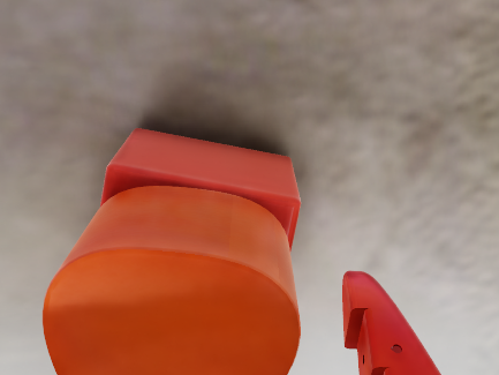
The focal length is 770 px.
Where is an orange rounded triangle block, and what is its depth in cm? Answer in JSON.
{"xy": [130, 299], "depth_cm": 11.1}
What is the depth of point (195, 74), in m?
0.180
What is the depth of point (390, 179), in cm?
18.5
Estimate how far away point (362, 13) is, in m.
0.177
